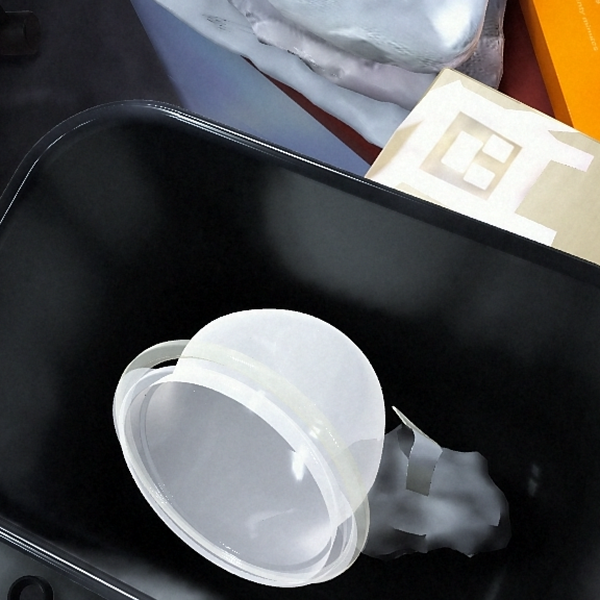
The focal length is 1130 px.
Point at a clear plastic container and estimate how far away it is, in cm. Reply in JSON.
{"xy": [294, 389], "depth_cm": 34.6}
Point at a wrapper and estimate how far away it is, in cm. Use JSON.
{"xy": [443, 494], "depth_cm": 38.4}
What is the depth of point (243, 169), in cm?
32.3
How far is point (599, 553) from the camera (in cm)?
30.2
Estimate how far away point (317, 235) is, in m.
0.345
